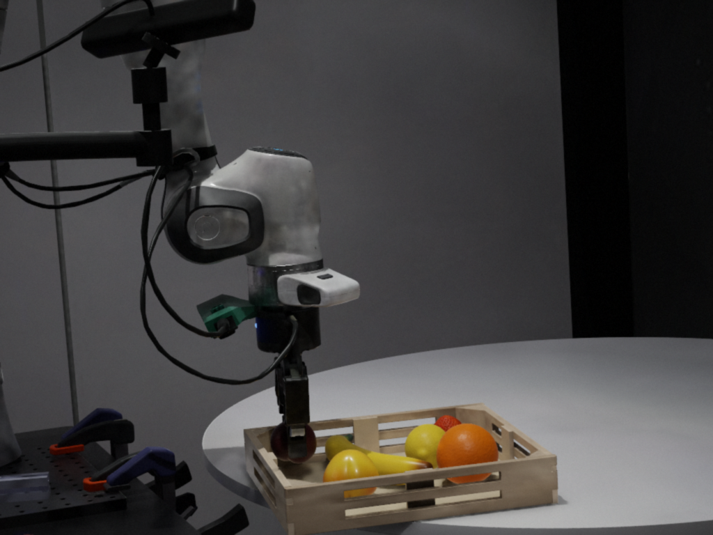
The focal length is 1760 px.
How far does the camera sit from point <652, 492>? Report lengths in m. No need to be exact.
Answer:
~1.9 m
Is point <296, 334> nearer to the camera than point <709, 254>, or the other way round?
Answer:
point <296, 334>
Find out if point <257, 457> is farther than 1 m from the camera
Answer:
yes
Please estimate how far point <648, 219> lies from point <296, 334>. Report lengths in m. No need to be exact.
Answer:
~1.5 m
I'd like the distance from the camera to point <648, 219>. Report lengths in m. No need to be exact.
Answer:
~3.3 m
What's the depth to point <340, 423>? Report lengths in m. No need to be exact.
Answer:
~2.1 m
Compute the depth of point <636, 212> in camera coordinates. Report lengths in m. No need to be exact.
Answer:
~3.4 m
